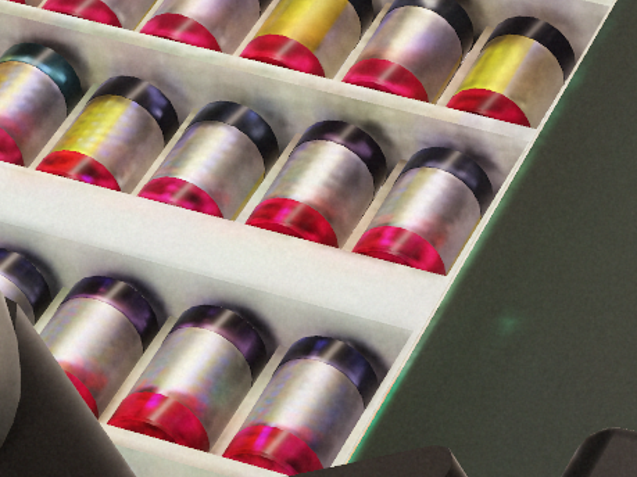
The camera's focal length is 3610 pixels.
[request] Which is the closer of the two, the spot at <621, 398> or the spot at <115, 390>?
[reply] From the camera's viewpoint, the closer of the spot at <621, 398> and the spot at <115, 390> is the spot at <621, 398>.
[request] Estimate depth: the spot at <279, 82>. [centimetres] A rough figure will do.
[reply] The range from the camera to the spot at <279, 82> is 72 cm.
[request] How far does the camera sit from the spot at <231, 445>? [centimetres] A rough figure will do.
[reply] The z-distance from the camera to the spot at <231, 445> is 64 cm.
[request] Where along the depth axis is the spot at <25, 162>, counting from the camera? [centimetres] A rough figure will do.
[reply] The spot at <25, 162> lies at roughly 72 cm from the camera.
